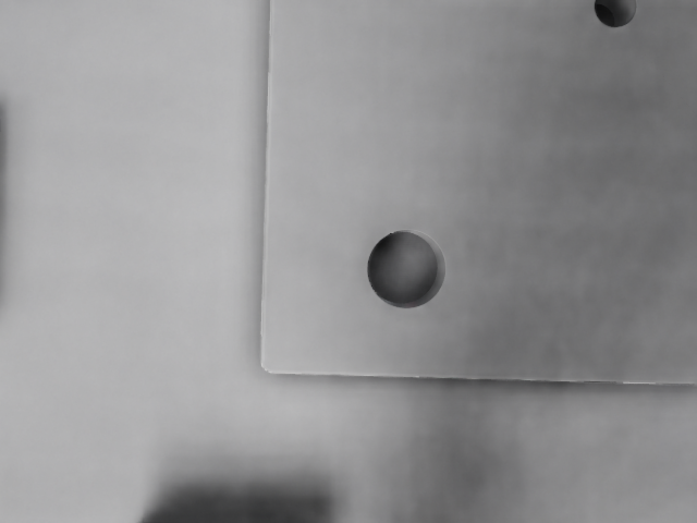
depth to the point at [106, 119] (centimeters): 19.3
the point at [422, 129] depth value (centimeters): 18.1
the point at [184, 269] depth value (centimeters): 19.4
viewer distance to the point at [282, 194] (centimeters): 18.0
